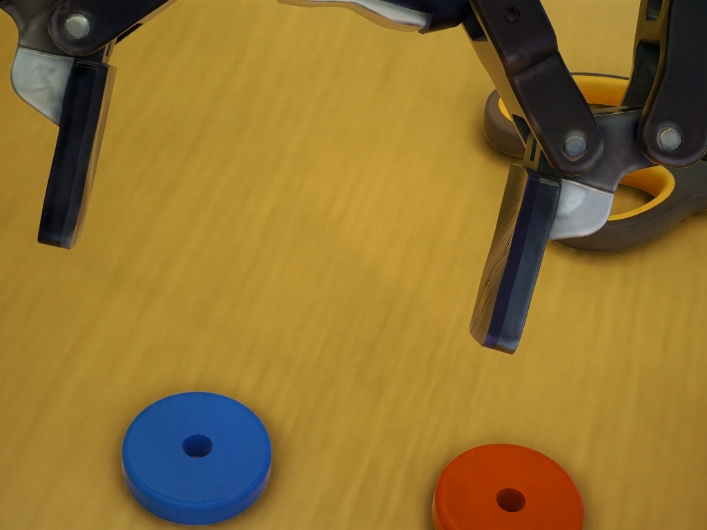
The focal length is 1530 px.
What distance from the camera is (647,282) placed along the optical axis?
0.46 meters

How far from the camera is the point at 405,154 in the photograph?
0.49 meters

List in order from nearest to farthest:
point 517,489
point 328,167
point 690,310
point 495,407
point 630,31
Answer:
point 517,489
point 495,407
point 690,310
point 328,167
point 630,31

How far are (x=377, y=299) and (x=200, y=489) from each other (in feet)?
0.30

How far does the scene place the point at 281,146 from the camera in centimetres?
48.9

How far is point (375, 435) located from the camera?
0.41 m

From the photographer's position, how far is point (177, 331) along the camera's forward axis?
429 millimetres

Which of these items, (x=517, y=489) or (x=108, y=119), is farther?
(x=108, y=119)

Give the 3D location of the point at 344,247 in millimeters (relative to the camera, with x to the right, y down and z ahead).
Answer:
(-3, -5, 459)

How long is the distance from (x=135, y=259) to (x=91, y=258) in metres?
0.01

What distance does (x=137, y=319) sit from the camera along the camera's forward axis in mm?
431

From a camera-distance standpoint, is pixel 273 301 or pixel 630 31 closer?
pixel 273 301

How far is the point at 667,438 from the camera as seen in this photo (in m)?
0.42

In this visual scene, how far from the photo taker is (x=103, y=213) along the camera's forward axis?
0.46 meters

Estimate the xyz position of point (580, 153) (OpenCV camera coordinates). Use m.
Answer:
(0.046, -0.022, 0.308)

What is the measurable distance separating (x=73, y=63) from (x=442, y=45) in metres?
0.25

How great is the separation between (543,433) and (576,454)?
0.01m
